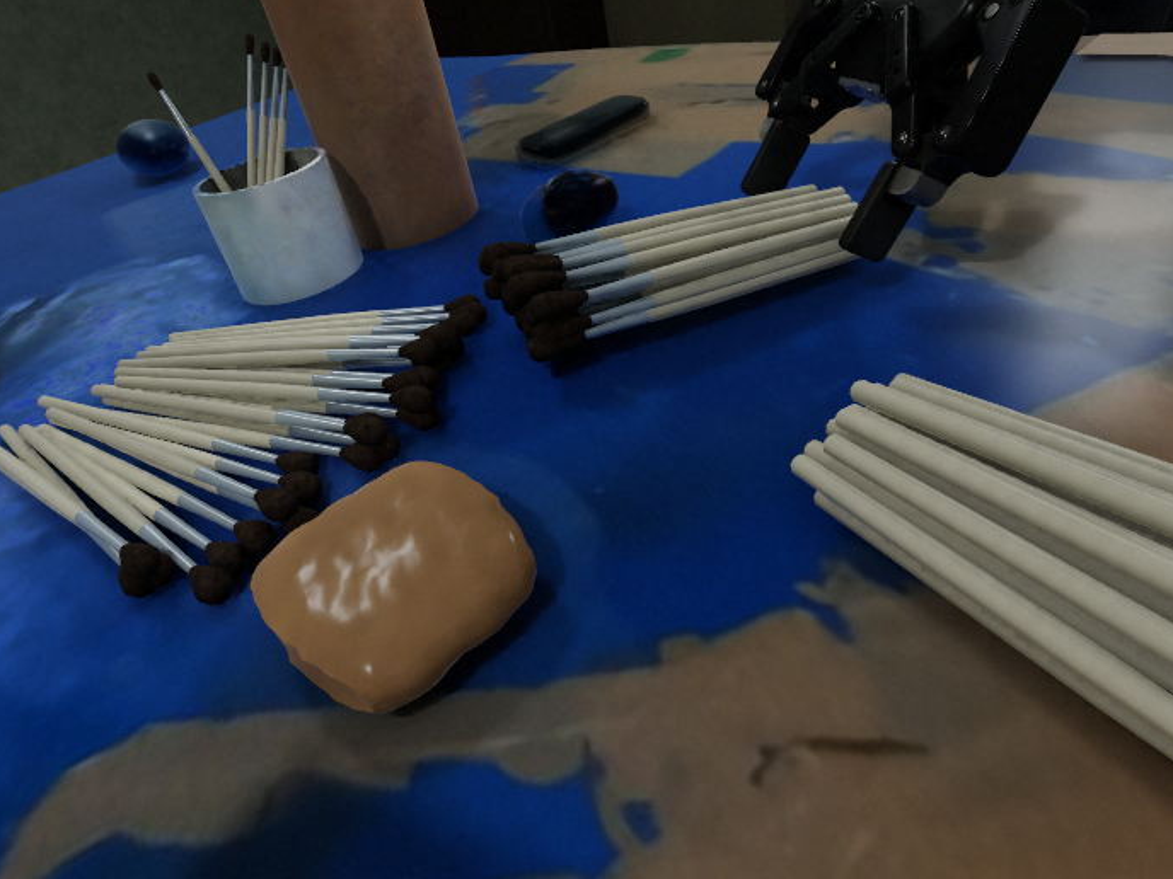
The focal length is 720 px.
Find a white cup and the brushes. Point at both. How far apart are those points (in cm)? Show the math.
White cup: pixel (287, 232), depth ≈ 42.7 cm
Brushes: pixel (270, 162), depth ≈ 46.5 cm
Gap in the image plane ≈ 5.9 cm
Depth gap = 46.5 - 42.7 = 3.8 cm
Straight-line distance = √(gap in the image plane² + depth gap²) = √(5.9² + 3.8²) = 7.0 cm
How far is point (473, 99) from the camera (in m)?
0.825
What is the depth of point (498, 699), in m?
0.191
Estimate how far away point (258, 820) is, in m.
0.177
